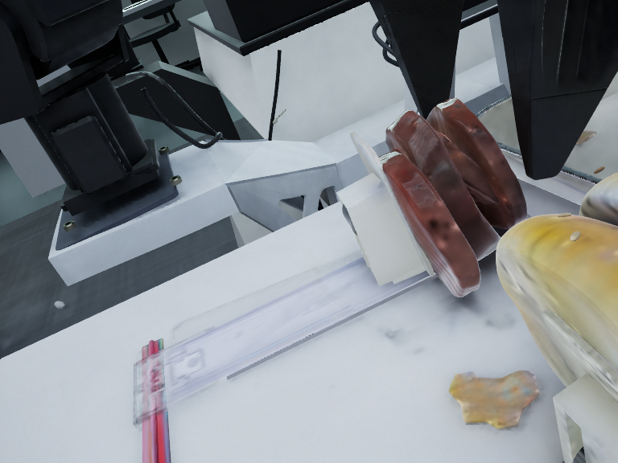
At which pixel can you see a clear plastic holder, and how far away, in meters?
(363, 281), 0.250 meters

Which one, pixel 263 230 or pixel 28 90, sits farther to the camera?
pixel 263 230

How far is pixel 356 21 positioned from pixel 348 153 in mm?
142

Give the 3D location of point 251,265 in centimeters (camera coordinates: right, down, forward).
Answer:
(-3.1, 1.9, 30.4)

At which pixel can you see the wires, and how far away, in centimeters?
(175, 96), 51.0 centimeters

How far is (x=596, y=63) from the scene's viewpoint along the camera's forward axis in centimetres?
17.3

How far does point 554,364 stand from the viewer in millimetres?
156

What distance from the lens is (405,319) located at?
22.4cm

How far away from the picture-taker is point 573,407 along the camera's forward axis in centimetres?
11.9

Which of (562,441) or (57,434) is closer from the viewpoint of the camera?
(562,441)

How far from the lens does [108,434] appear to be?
22.9 centimetres

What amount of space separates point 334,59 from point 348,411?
0.462 meters

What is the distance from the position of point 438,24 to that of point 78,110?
20.7cm

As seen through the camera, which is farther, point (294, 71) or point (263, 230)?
point (263, 230)

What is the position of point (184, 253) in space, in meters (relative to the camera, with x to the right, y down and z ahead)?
(-0.467, 0.083, 2.113)

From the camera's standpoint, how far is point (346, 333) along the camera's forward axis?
0.753ft

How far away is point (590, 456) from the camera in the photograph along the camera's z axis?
11.7 cm

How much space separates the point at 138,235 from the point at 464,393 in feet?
0.761

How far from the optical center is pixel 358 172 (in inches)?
21.73
